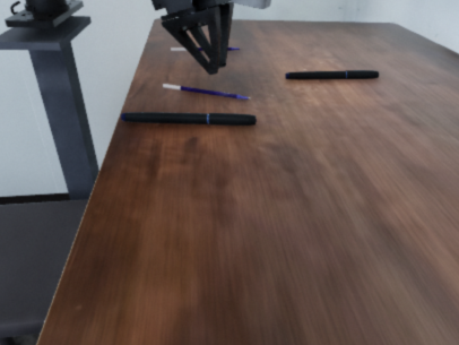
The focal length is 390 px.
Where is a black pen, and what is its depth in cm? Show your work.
Location: (201, 120)
Endpoints: (121, 116), (206, 119)
Apparent size = √((206 - 121)² + (119 - 116)²) = 85 px
Actual size ≈ 9.4 cm
Depth = focal length × actual size / apparent size = 390 × 9.4 / 85 = 43.1 cm
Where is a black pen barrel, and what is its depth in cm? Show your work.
Location: (300, 75)
Endpoints: (284, 75), (347, 75)
Apparent size = 347 - 284 = 63 px
Actual size ≈ 9.7 cm
Depth = focal length × actual size / apparent size = 390 × 9.7 / 63 = 60.0 cm
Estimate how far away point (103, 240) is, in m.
0.276
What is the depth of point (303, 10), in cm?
127.2
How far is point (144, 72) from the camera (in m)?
0.581
